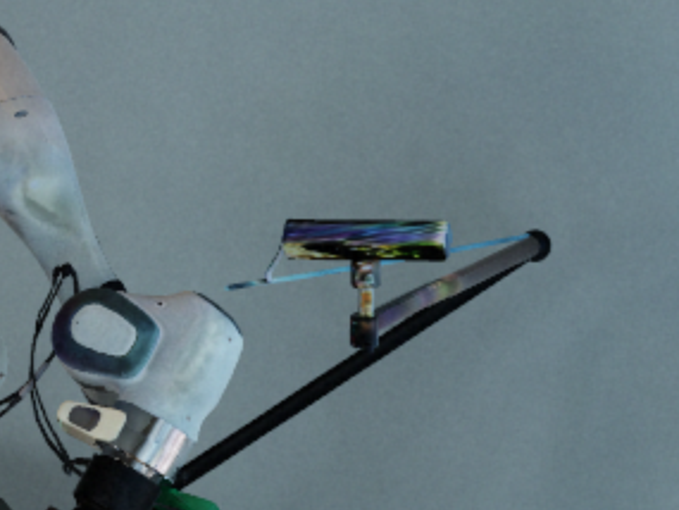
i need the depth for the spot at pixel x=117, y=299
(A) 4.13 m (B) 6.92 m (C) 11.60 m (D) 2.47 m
A
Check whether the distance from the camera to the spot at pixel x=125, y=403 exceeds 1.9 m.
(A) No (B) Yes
B
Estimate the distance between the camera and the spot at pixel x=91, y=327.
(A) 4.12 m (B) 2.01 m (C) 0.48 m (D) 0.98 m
A
